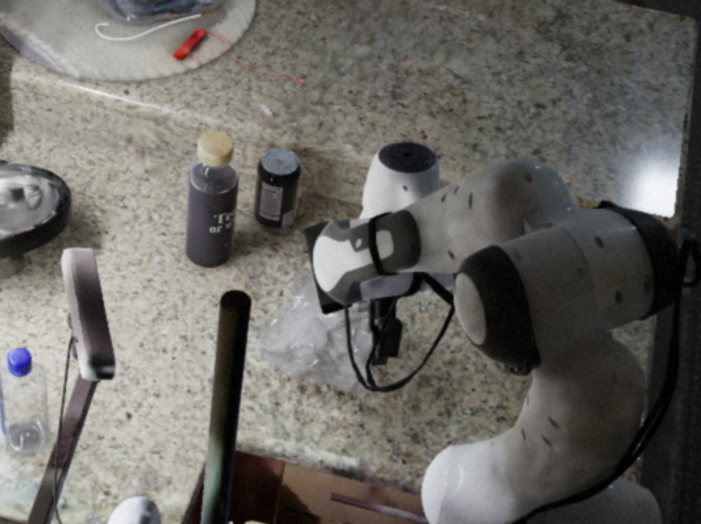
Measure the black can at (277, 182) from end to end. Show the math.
Physical size ~ 12.5 cm
Opposite edges: (273, 228), (281, 148)
Size in the image = sqrt((281 - 273)**2 + (228 - 148)**2) = 80 px
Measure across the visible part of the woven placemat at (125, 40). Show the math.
Physical size ~ 36.9 cm
Opposite edges: (5, 40), (240, 40)
Size in the image = 240 - 5 = 235 px
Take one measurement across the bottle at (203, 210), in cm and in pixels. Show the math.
Physical size ~ 7.0 cm
Opposite edges: (186, 209), (235, 213)
Size in the image = sqrt((235 - 186)**2 + (213 - 209)**2) = 49 px
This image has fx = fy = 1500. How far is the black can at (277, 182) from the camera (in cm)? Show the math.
Distance = focal length * physical size / size in the image = 1500 * 12.5 / 80 = 234.4 cm
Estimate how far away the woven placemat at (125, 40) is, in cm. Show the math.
Distance = focal length * physical size / size in the image = 1500 * 36.9 / 235 = 235.5 cm
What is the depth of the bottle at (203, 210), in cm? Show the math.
Distance = focal length * physical size / size in the image = 1500 * 7.0 / 49 = 214.3 cm
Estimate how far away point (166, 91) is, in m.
2.312
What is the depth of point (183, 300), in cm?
219.5
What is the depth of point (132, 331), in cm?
214.9
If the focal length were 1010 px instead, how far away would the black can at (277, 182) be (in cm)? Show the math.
Distance = focal length * physical size / size in the image = 1010 * 12.5 / 80 = 157.8 cm
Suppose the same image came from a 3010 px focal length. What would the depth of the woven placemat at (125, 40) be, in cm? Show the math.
Distance = focal length * physical size / size in the image = 3010 * 36.9 / 235 = 472.6 cm
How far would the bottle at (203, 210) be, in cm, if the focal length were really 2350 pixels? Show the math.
Distance = focal length * physical size / size in the image = 2350 * 7.0 / 49 = 335.7 cm
